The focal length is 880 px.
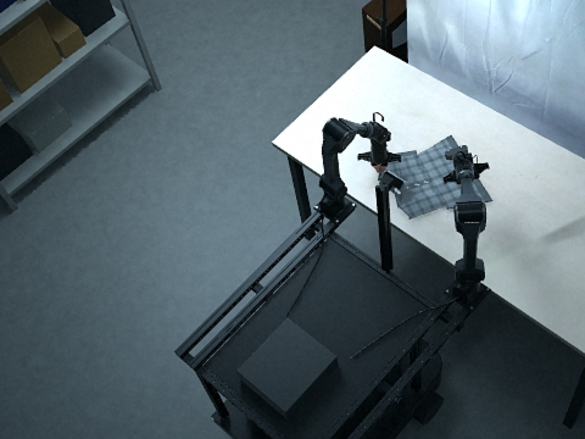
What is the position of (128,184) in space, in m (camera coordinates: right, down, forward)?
(-0.834, -0.177, 4.471)

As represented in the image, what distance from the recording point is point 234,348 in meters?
3.092

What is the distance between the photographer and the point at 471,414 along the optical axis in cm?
361.2

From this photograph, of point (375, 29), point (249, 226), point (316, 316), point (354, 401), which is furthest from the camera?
point (249, 226)

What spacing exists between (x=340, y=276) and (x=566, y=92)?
1.102 m

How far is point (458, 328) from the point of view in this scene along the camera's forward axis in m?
3.033

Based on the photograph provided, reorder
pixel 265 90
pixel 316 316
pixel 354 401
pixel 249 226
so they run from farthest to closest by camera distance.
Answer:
pixel 265 90 > pixel 249 226 > pixel 316 316 > pixel 354 401

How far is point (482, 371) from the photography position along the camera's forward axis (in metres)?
3.705

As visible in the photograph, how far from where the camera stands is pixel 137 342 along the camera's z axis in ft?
13.066

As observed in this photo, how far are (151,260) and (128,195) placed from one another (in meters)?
0.416

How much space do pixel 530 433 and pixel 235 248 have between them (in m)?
1.567

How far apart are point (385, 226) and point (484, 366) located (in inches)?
44.11

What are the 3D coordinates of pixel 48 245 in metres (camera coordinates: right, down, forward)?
(-1.204, 0.129, 4.330)

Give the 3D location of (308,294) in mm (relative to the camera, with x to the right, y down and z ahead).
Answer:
(59, 270, 3170)

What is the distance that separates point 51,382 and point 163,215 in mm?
962

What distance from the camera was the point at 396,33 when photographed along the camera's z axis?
3.904 meters

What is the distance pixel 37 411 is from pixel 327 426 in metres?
1.574

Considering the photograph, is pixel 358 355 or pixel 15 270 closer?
pixel 358 355

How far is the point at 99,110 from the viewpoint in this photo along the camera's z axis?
4621 mm

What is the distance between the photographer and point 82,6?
13.748ft

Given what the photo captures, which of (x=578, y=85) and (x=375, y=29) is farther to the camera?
(x=375, y=29)

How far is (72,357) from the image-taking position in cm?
398.0

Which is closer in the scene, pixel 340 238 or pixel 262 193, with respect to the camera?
pixel 340 238
